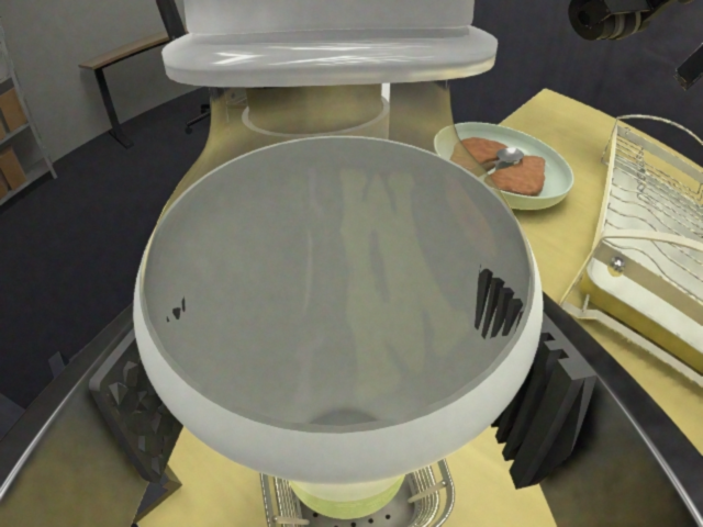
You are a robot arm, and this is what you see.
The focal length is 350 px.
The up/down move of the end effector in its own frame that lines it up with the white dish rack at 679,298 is 68mm down.
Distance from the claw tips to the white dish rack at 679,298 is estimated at 311mm.
